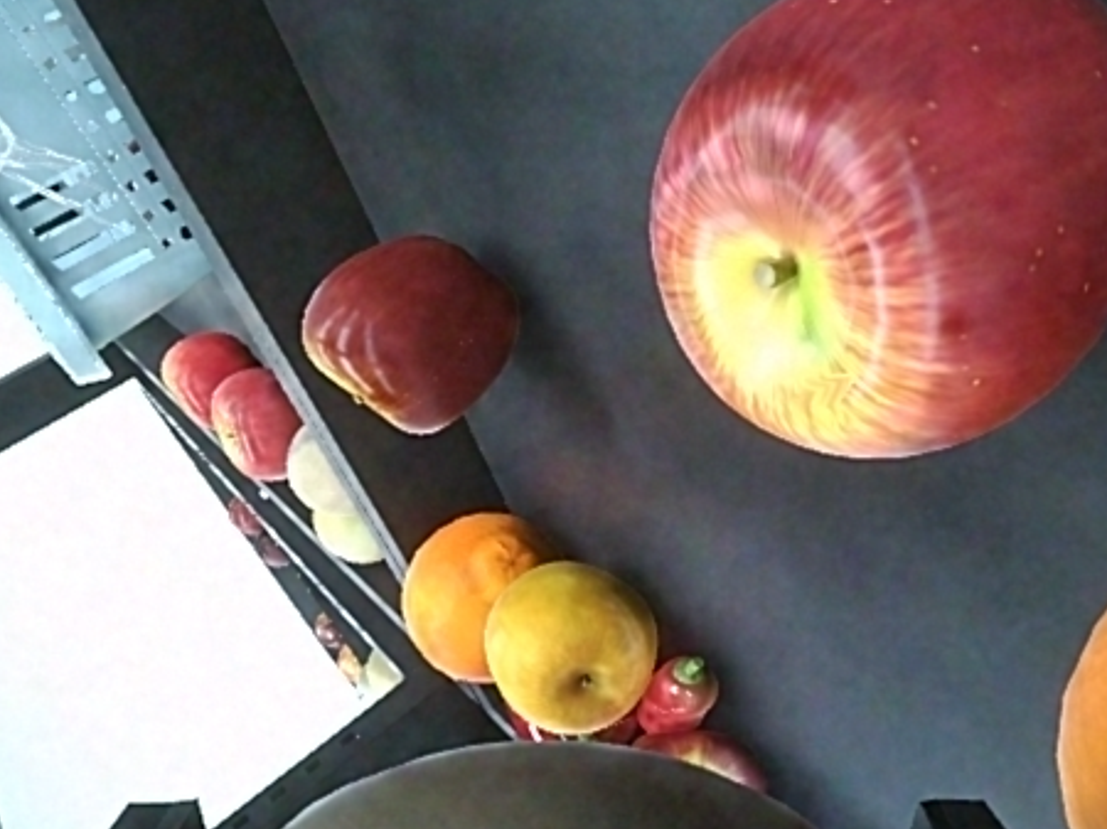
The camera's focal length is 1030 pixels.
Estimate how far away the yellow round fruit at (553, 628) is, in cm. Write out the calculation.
Actual size ≈ 8.4 cm
Edges: (510, 585), (631, 706)
Size in pixels = √((631 - 510)² + (706 - 585)²) = 171 px
Distance from the camera = focal length × actual size / size in pixels = 1030 × 8.4 / 171 = 50.6 cm
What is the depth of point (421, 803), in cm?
7.6
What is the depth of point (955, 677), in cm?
33.6
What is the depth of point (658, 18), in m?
0.256
